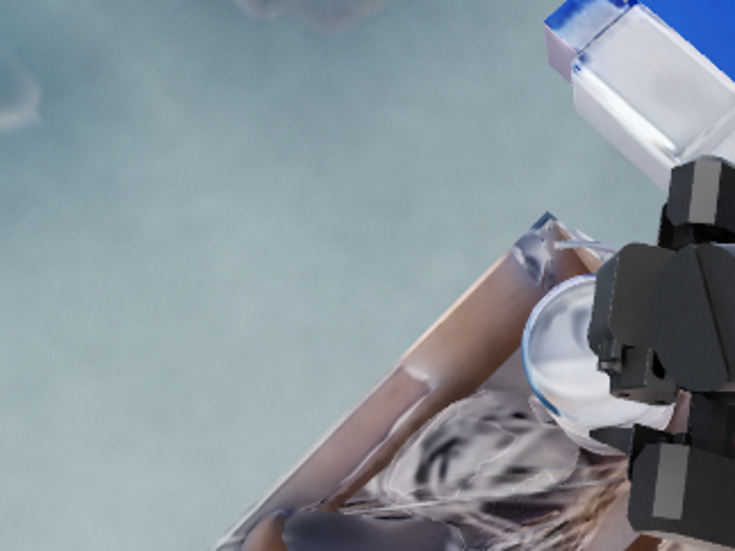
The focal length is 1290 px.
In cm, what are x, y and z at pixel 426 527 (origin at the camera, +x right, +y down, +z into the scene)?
(3.6, 14.3, 75.4)

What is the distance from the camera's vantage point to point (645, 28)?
0.712m

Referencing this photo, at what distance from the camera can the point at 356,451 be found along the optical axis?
30.86 inches

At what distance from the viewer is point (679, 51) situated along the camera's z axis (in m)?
0.703

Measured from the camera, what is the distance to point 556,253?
0.796 meters

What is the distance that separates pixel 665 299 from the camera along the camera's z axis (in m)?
0.497

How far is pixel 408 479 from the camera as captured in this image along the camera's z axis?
30.97 inches

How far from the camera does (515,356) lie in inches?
31.19

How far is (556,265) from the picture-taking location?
0.803m

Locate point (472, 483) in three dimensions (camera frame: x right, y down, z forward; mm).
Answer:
(65, 126, 790)

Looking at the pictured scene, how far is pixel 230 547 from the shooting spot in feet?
2.488
